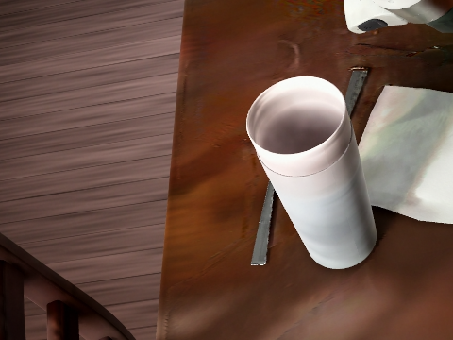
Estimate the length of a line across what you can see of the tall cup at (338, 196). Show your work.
Real size ≈ 7.7 cm
Edge pixels: (288, 215), (366, 186)
Apparent size = √((366 − 288)² + (215 − 186)²) = 83 px
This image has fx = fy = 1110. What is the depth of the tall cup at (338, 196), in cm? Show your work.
Distance from the camera = focal length × real size ÷ apparent size = 1110 × 7.7 ÷ 83 = 103.0 cm
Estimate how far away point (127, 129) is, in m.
2.344
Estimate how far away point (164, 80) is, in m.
2.407
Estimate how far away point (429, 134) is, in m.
1.171
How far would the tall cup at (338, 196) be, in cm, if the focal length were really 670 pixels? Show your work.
Distance from the camera = focal length × real size ÷ apparent size = 670 × 7.7 ÷ 83 = 62.2 cm
